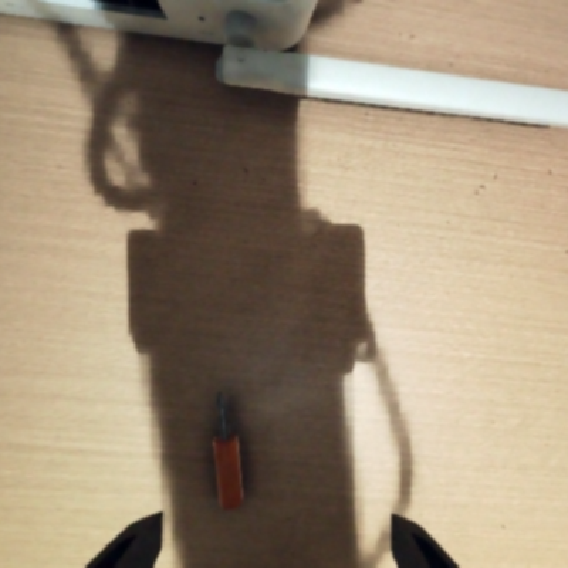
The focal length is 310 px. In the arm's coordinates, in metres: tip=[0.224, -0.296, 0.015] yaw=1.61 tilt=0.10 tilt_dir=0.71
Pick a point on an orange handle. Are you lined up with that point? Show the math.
Orange handle: at (229, 467)
Where the gripper would land: (273, 417)
Gap right in the picture ≈ -0.022 m
Gap up in the picture ≈ -0.018 m
Picture right, in the arm's axes = (cos(yaw), sin(yaw)) = (cos(1.61), sin(1.61)) = (-0.039, 0.999)
Picture up, in the arm's axes = (-sin(yaw), cos(yaw)) = (-0.999, -0.039)
Move = gap right × picture right + gap up × picture up = -0.022 × (-0.039, 0.999) + (-0.018) × (-0.999, -0.039) = (0.019, -0.021) m
Target = tip + move = (0.224, -0.296) + (0.019, -0.021) = (0.243, -0.317) m
Length of the move = √(0.019² + (-0.021)²) = 0.028 m
Lined up (within 0.02 m)? 0.028 ≥ 0.02, so no
